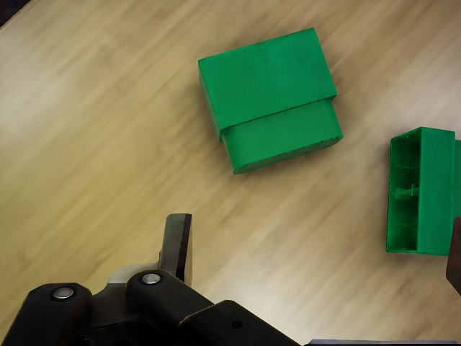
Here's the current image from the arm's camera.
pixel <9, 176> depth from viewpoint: 276 millimetres
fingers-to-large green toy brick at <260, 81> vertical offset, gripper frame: up: 36 millimetres
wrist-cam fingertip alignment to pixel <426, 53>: right: 87 millimetres, then up: 46 millimetres
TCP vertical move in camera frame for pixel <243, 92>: up
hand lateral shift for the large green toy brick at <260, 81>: left: 13 millimetres
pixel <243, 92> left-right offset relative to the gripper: left: 21 millimetres
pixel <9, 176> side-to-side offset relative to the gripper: left: 148 millimetres
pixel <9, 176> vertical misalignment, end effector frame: down: 15 millimetres
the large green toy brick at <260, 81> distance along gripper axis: 100 millimetres
